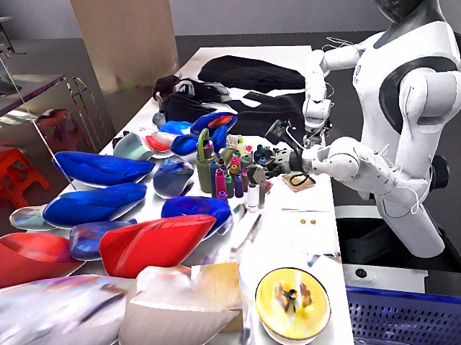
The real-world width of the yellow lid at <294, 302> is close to 188 mm.
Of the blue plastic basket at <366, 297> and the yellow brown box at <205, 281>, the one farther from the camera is the blue plastic basket.
